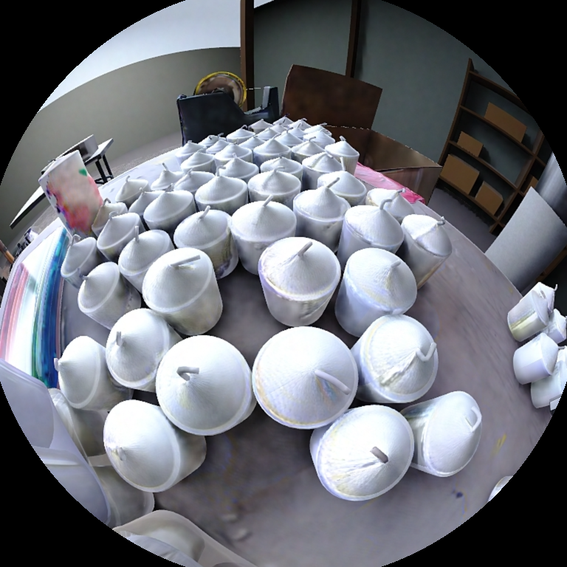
Input: Give the depth of the white candle at [195, 403] relative to the camera. (Unit: mm) Just the number.
Output: 55
Input: Give the depth of the spot at pixel [210, 428] relative to the camera. (Unit: mm) Just the number.
Output: 54
Input: Give the depth of the spot at pixel [218, 404] relative to the camera. (Unit: mm) Just the number.
Output: 57
Input: Give the depth of the spot at pixel [145, 382] relative to the camera. (Unit: mm) Just the number.
Output: 63
